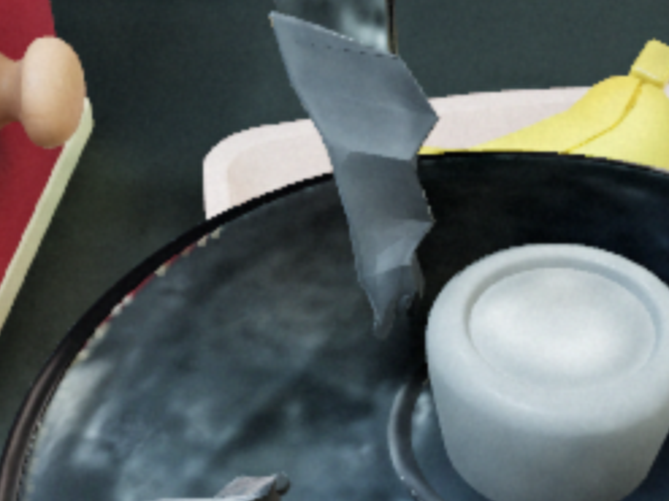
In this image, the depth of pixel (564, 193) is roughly 205 mm.
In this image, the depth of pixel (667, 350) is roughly 157 mm.
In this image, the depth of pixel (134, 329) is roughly 189 mm.
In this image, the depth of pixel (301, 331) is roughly 185 mm.
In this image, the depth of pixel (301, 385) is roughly 178 mm.
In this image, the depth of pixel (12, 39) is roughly 397 mm.
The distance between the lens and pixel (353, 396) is 176 mm.
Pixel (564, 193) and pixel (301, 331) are 41 mm apart.
